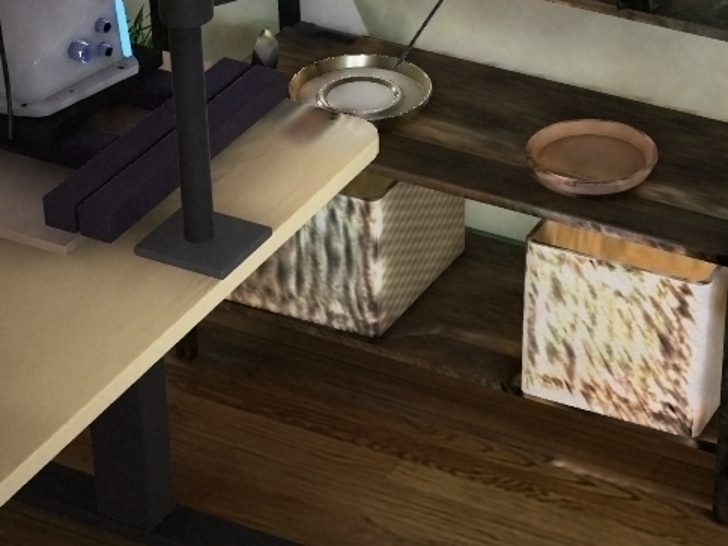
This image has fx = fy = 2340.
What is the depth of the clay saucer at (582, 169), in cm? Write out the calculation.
Real span ≈ 17.8 cm
Opposite edges: (526, 156), (657, 156)
Apparent span = 657 - 526 = 131 px
Distance = focal length * real span / apparent span = 2340 * 17.8 / 131 = 318.0 cm
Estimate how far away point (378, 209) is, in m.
3.256
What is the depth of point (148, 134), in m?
2.572
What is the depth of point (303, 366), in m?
3.510
